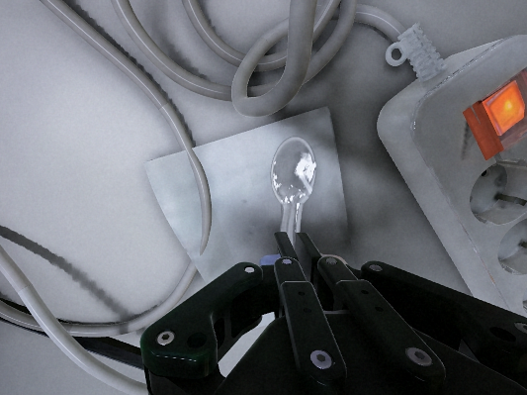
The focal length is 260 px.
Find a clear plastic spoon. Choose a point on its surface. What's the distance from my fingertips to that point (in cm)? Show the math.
Where the fingertips would meet: at (289, 245), depth ≈ 16.9 cm
Clear plastic spoon: at (298, 169), depth ≈ 15.5 cm
Forward = object depth - fingertip depth = 15.5 - 16.9 = -1.4 cm
Right of the fingertips ≈ 0.3 cm
Down from the fingertips ≈ -4.8 cm
Straight-line distance = sqrt(forward^2 + right^2 + down^2) = sqrt((-1.4)^2 + 0.3^2 + (-4.8)^2) = 5.0 cm
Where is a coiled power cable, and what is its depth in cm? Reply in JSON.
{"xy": [305, 33], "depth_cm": 8.3}
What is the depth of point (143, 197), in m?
0.182
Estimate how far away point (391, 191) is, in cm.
18.6
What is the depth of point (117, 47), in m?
0.157
